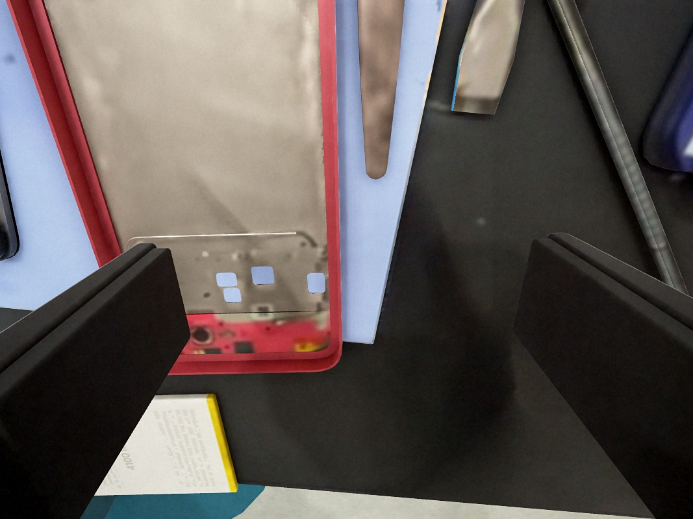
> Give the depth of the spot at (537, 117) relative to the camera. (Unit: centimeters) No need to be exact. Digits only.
10
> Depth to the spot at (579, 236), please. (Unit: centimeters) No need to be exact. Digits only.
12
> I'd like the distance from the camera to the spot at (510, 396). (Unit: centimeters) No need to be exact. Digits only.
15
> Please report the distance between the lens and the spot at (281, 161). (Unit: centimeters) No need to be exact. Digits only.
10
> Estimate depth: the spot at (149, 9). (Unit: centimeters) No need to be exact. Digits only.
8
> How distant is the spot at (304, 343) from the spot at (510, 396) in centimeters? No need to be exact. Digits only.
9
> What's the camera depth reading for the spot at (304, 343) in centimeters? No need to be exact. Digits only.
12
